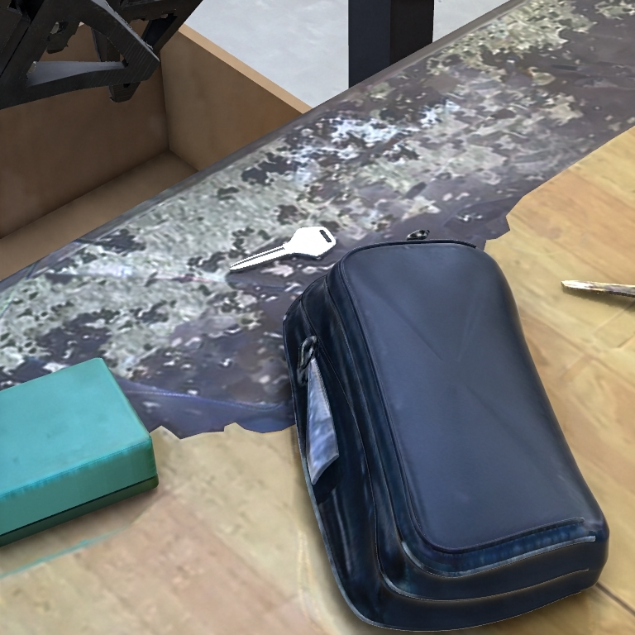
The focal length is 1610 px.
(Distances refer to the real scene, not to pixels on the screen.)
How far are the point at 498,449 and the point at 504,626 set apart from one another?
7.8cm

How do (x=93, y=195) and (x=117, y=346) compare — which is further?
(x=93, y=195)

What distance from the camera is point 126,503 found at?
76.1 cm

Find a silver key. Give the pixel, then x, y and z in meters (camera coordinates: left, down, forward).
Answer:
[302,245], at (0.008, -0.040, 0.891)

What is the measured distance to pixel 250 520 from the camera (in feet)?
2.467

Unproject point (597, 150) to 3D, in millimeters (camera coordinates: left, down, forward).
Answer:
(-165, -98, 950)

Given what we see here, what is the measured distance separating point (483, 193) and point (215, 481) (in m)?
0.260

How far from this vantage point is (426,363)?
74.7cm

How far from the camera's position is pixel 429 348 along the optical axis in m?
0.756

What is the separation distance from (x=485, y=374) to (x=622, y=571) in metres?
0.108

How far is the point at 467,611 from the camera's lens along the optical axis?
696 millimetres

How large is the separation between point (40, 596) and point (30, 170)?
0.482 m

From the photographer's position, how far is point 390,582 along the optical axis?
687 millimetres

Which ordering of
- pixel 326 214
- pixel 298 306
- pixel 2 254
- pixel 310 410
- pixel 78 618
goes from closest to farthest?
pixel 78 618, pixel 310 410, pixel 298 306, pixel 326 214, pixel 2 254

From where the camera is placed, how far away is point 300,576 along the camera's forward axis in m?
0.728

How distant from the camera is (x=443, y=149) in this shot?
3.135 feet

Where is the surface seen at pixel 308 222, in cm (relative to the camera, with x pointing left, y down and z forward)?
(0.5, -5.4, 90.9)

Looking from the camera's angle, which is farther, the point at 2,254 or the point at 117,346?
the point at 2,254
